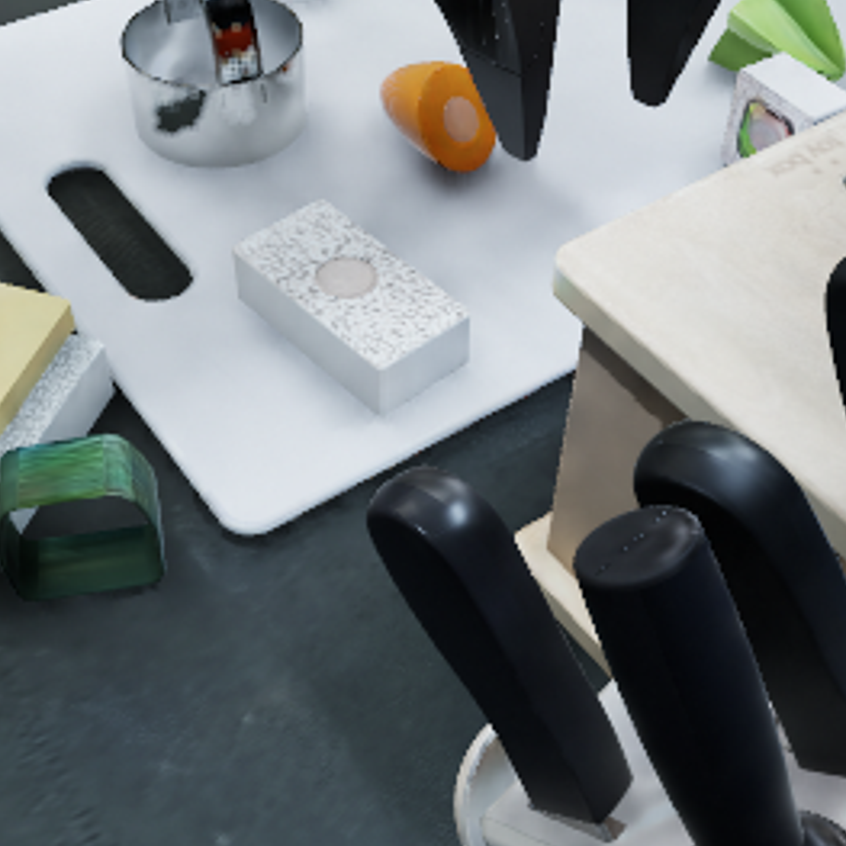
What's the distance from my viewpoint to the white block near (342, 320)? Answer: 37.1 centimeters.
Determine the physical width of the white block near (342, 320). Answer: 4.1 centimeters.
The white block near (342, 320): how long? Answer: 7.4 centimeters.
